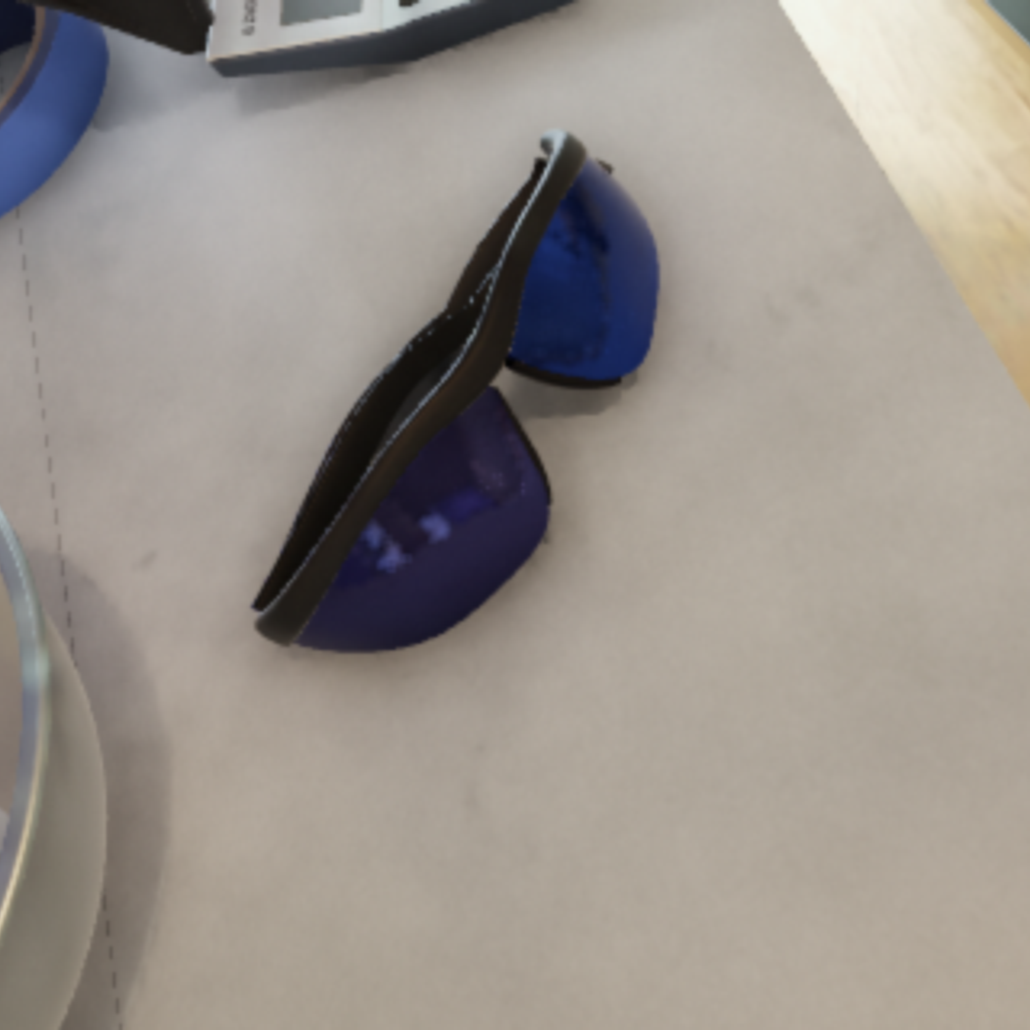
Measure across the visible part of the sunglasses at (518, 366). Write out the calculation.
Actual span ≈ 12.3 cm
Opposite edges: (330, 649), (632, 196)
Span in pixels = √((632 − 330)² + (649 − 196)²) = 544 px
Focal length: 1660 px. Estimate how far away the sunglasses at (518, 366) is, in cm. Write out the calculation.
Depth = focal length × actual span ÷ span in pixels = 1660 × 12.3 ÷ 544 = 37.5 cm
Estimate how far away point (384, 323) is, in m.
0.415
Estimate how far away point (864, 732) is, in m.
0.306
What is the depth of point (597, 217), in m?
0.366
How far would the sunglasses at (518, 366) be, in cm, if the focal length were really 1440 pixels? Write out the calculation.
Depth = focal length × actual span ÷ span in pixels = 1440 × 12.3 ÷ 544 = 32.6 cm
